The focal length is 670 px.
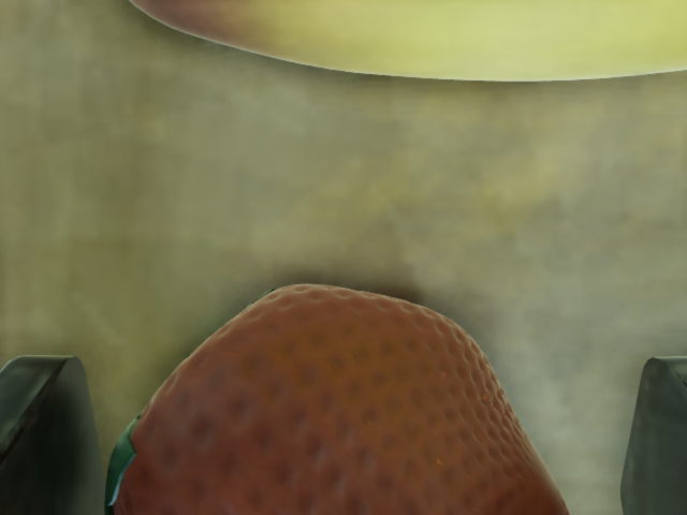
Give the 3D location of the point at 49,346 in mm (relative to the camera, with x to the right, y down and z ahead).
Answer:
(-39, 12, 90)

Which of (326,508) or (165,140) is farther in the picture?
(165,140)

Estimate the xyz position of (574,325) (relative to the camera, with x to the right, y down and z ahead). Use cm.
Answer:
(3.1, 0.9, 8.9)

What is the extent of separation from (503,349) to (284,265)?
0.032 meters

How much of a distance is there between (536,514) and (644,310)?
0.039m

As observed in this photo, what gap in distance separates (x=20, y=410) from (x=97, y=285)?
0.028 meters

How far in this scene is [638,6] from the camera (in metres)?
0.044

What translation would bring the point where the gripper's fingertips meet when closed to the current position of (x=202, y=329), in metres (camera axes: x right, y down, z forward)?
(-0.021, -0.008, 0.008)

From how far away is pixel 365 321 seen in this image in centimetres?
6.3

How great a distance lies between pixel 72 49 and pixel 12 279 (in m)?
0.031

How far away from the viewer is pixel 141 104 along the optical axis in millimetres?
78

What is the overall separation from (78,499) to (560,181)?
2.58 inches

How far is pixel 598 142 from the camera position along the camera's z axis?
80 millimetres

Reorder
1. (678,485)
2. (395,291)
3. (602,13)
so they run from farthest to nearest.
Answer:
(395,291)
(678,485)
(602,13)

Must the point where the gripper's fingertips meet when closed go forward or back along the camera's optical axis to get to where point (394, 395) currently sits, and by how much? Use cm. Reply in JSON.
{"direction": "back", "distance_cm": 2.2}

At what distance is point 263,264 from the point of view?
8.5 cm

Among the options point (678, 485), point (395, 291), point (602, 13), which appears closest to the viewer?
point (602, 13)

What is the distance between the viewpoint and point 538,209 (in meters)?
0.083

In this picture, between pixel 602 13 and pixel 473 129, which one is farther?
pixel 473 129

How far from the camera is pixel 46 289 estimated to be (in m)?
0.086

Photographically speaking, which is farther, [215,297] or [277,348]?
[215,297]

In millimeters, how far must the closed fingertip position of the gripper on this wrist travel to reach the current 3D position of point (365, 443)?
26

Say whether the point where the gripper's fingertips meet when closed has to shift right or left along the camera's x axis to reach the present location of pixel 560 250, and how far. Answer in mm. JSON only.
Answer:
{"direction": "right", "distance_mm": 25}

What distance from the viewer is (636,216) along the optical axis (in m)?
0.083

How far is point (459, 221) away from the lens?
83 mm

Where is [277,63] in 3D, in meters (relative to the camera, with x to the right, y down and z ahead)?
(-0.007, -0.022, 0.076)
